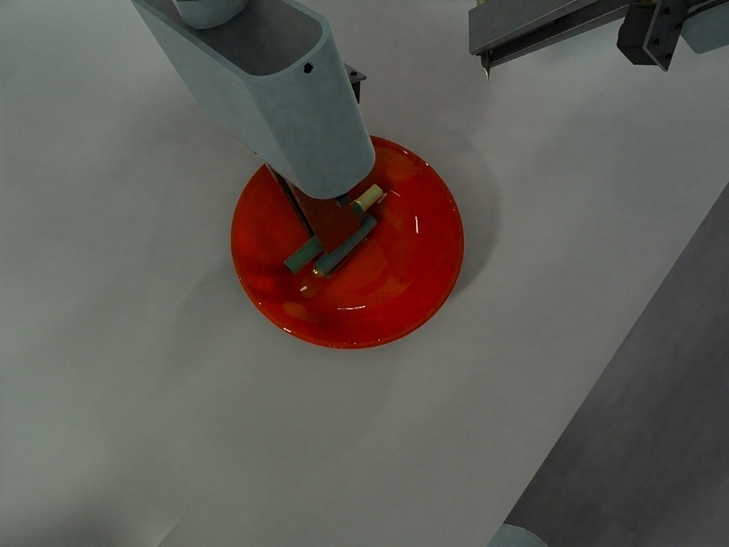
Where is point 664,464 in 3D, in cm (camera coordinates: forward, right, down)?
(130.3, 53.0, 33.8)

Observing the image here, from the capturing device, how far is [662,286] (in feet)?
4.571

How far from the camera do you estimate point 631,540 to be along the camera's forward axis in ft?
4.148

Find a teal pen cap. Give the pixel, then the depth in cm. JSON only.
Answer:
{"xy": [340, 252], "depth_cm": 51.4}

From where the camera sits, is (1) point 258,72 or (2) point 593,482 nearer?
(1) point 258,72

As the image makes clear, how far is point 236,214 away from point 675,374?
1.101 m

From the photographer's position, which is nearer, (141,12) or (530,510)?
(141,12)

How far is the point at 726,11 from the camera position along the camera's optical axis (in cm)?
38.2

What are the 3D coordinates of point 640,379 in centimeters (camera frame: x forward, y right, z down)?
(134.2, 50.2, 19.4)

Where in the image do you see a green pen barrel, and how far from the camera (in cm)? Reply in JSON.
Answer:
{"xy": [293, 263], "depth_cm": 49.7}

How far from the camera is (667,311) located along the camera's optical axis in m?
1.380

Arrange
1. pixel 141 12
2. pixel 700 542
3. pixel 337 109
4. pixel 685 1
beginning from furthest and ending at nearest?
pixel 700 542, pixel 141 12, pixel 685 1, pixel 337 109

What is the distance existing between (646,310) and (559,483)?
361 millimetres

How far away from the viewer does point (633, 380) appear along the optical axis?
1.341 m

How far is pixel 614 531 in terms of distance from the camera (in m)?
1.267

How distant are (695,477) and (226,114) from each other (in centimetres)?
119.4

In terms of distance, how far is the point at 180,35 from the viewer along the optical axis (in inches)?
14.34

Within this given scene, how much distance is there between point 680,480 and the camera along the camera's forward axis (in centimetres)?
129.7

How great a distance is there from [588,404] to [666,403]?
14.4 centimetres
